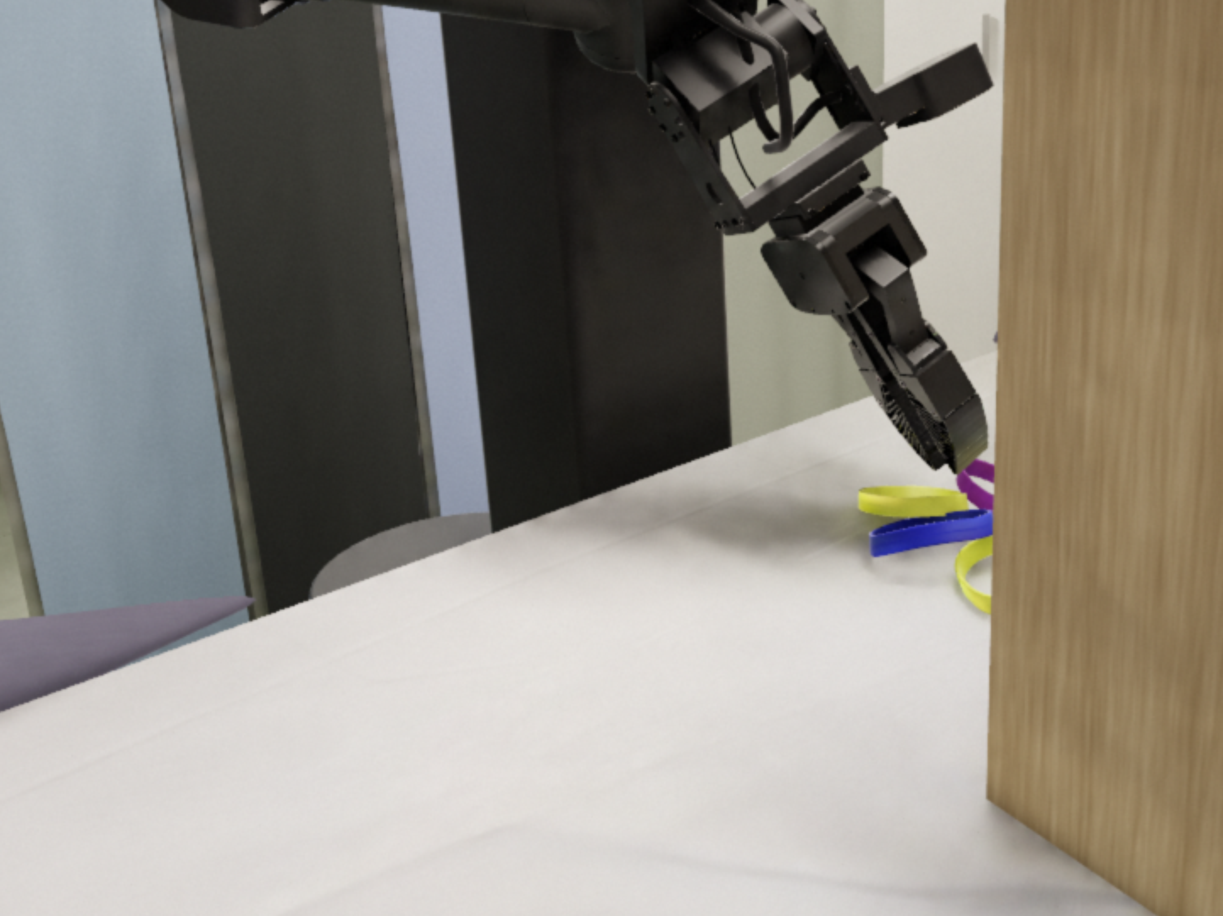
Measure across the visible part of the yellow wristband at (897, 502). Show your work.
Physical span ≈ 6.5 cm
Opposite edges: (859, 502), (968, 502)
Span in the image = 968 − 859 = 109 px
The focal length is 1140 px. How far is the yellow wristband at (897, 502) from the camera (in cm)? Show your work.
Depth = focal length × physical span / span in the image = 1140 × 6.5 / 109 = 68.0 cm
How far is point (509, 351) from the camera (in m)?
0.88
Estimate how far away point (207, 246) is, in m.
1.53
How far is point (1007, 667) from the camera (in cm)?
42.4
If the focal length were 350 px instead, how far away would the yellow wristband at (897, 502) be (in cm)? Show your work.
Depth = focal length × physical span / span in the image = 350 × 6.5 / 109 = 20.9 cm
